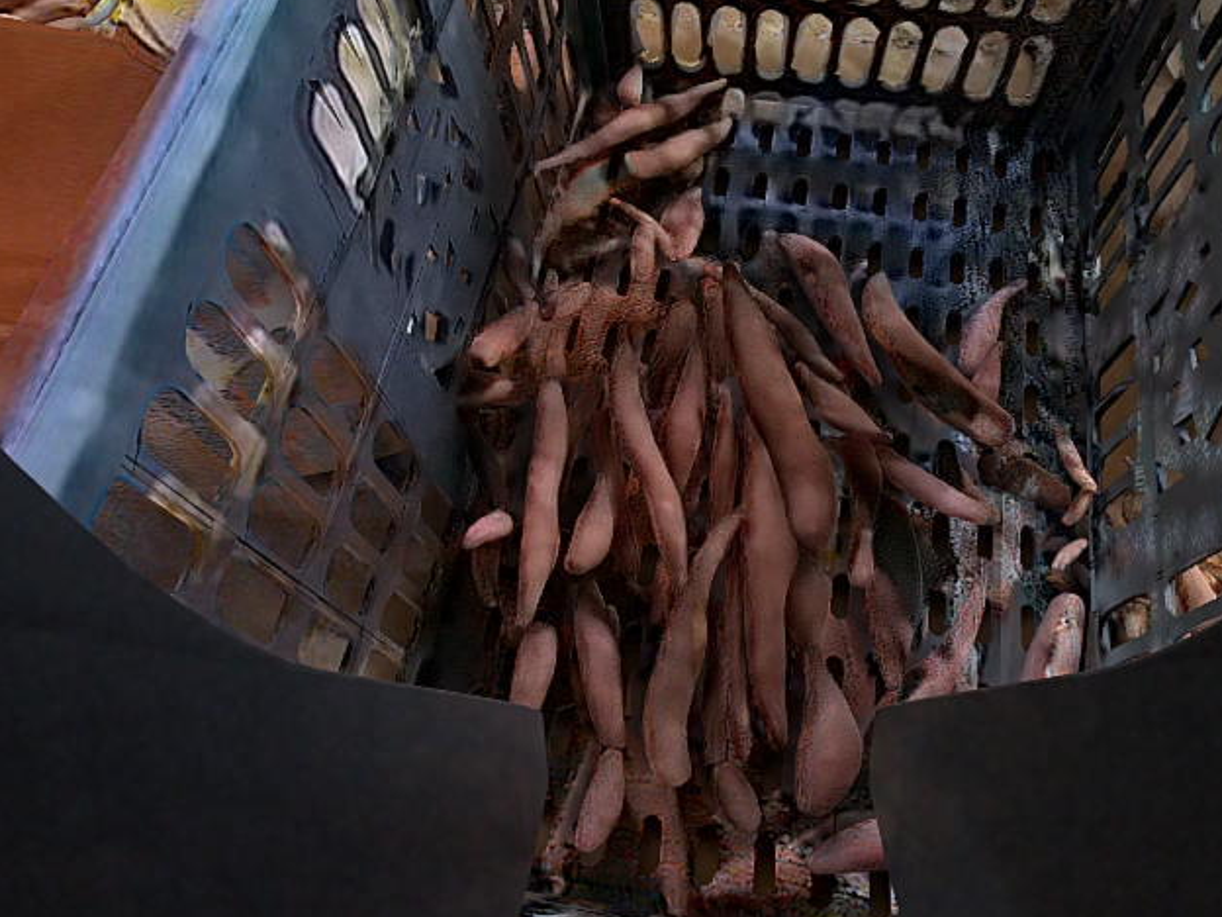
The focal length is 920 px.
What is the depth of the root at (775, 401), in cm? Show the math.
Actual size ≈ 13.1 cm
Endpoints: (725, 260), (827, 544)
Size in the image = √((827 - 725)² + (544 - 260)²) = 302 px
Depth = focal length · actual size / size in the image = 920 · 13.1 / 302 = 39.9 cm
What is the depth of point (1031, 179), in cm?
54.9
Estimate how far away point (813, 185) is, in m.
0.545
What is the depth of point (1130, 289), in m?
0.432
